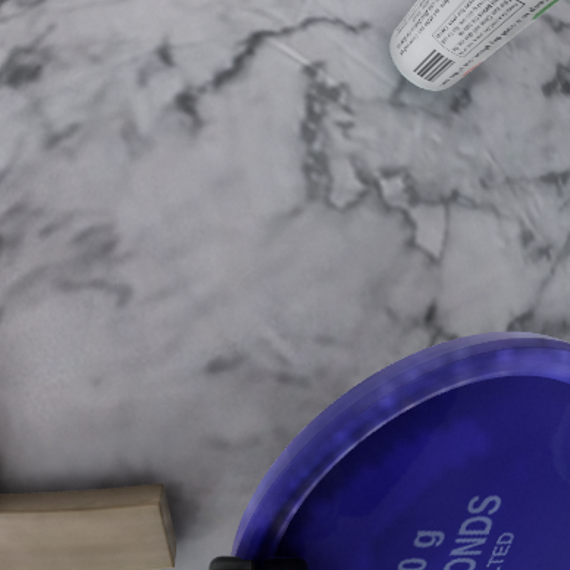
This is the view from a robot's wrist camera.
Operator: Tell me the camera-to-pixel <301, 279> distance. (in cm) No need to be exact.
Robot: 15 centimetres
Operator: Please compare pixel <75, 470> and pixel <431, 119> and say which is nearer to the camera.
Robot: pixel <75, 470>
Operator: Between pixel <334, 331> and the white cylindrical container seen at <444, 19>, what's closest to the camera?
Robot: the white cylindrical container seen at <444, 19>
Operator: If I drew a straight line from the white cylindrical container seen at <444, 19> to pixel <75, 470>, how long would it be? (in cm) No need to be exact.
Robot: 18 centimetres
